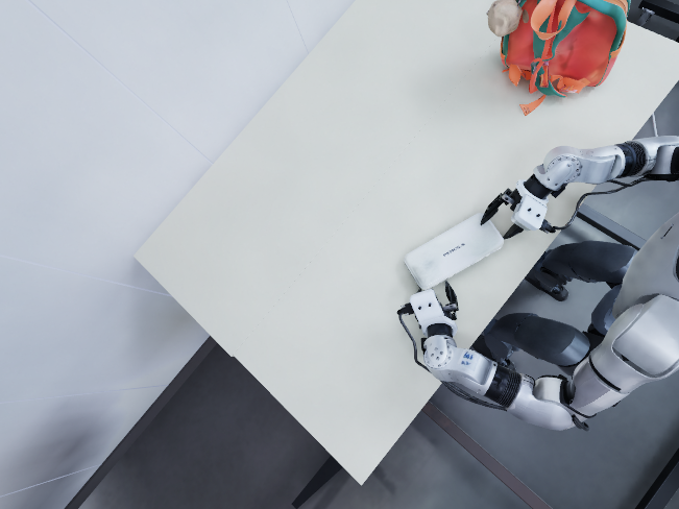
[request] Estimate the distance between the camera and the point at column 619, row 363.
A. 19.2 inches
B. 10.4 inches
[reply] A
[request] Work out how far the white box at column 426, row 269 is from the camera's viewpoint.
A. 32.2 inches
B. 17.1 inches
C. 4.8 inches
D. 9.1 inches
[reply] A
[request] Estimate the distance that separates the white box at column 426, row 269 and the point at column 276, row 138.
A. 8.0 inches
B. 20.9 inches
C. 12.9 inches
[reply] B
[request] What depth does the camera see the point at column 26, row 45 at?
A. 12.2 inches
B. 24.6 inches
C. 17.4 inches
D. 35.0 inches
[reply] B
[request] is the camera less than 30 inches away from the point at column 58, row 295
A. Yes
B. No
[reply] B
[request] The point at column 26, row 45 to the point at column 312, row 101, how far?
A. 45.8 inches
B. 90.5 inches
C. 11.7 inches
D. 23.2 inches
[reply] D
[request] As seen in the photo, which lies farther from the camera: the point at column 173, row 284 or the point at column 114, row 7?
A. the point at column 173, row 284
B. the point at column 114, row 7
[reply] A
